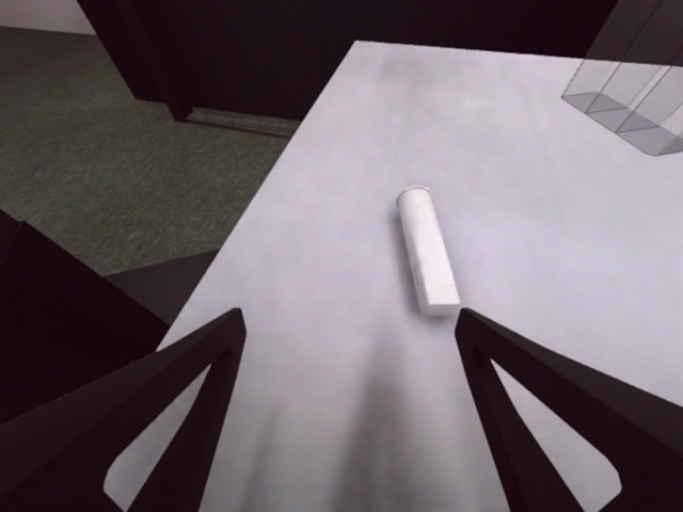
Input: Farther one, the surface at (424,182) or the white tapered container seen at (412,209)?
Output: The surface at (424,182)
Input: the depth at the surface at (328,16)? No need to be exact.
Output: 103 cm
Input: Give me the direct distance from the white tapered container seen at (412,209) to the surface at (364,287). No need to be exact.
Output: 6 cm
